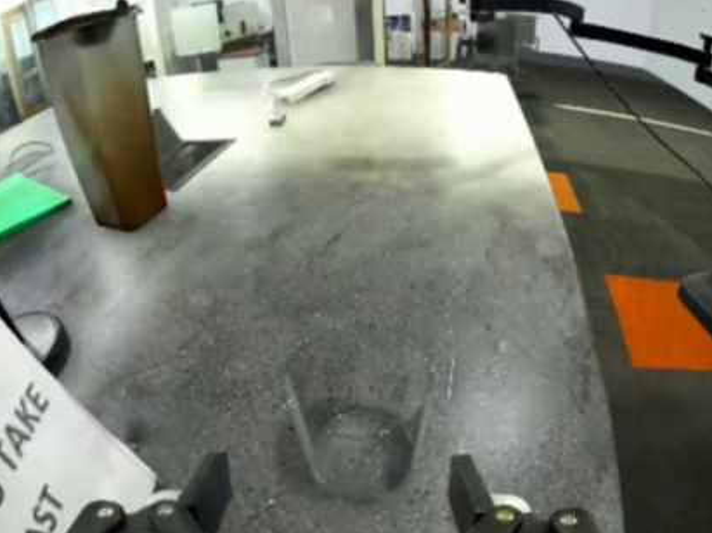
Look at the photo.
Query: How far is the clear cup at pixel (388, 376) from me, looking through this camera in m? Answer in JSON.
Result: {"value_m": 0.280}
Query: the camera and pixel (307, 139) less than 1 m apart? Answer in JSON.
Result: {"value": true}
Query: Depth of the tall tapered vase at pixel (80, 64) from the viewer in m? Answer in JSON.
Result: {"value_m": 0.393}
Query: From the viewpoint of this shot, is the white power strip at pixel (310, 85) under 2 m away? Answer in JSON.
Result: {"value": true}
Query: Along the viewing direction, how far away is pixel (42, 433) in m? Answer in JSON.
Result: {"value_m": 0.182}
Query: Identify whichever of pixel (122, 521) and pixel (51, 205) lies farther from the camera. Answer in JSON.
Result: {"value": "pixel (51, 205)"}
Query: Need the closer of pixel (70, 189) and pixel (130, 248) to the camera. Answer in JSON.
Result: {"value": "pixel (130, 248)"}
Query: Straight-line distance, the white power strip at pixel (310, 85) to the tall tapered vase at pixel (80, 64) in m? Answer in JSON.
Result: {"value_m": 0.724}
